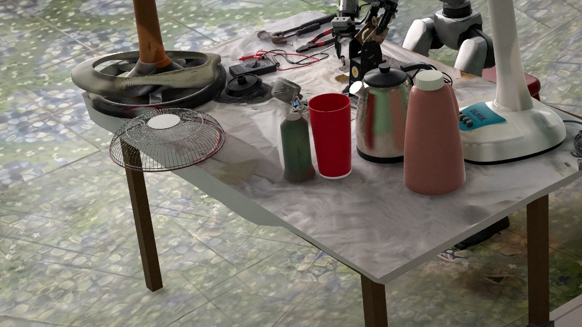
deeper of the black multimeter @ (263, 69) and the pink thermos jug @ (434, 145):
The black multimeter
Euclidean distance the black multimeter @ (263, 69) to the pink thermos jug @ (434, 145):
3.1ft
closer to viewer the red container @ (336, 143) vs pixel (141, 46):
The red container @ (336, 143)
